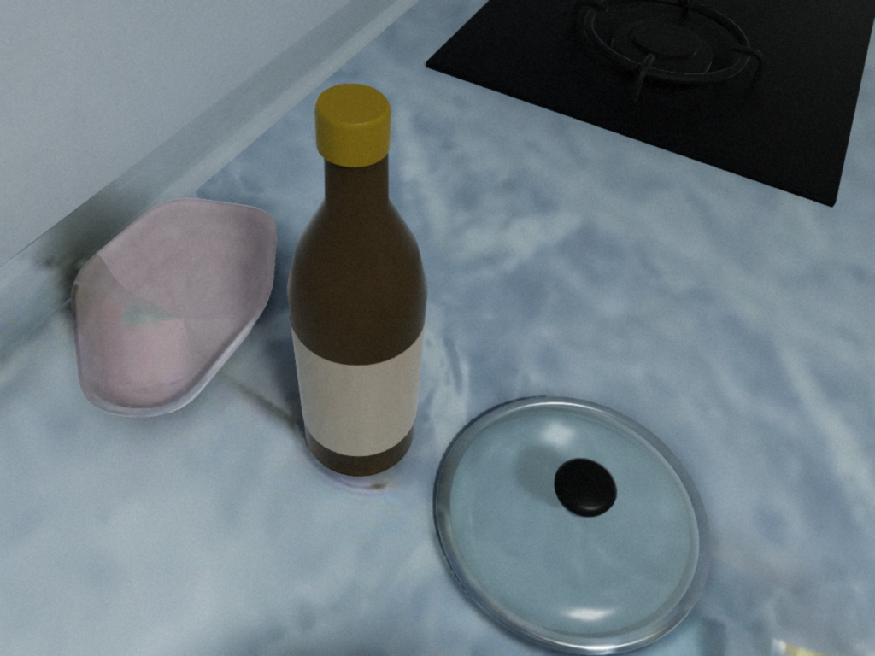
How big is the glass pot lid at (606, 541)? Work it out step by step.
Actual size ≈ 16.5 cm
Endpoints: (445, 461), (702, 589)
Size in the image = √((702 - 445)² + (589 - 461)²) = 287 px
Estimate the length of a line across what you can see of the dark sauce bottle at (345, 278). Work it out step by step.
Actual size ≈ 6.7 cm
Endpoints: (289, 274), (427, 285)
Size in the image = √((427 - 289)² + (285 - 274)²) = 138 px
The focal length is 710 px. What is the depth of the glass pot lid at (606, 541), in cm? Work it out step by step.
Depth = focal length × actual size / size in the image = 710 × 16.5 / 287 = 40.8 cm
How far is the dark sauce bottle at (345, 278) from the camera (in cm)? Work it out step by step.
Depth = focal length × actual size / size in the image = 710 × 6.7 / 138 = 34.5 cm
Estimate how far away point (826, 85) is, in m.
0.77
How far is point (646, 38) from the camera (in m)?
0.77
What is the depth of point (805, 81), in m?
0.77
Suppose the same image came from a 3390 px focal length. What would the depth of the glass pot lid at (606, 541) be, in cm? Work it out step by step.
Depth = focal length × actual size / size in the image = 3390 × 16.5 / 287 = 194.9 cm
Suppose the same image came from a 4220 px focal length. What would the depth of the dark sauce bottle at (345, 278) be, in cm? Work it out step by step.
Depth = focal length × actual size / size in the image = 4220 × 6.7 / 138 = 204.9 cm
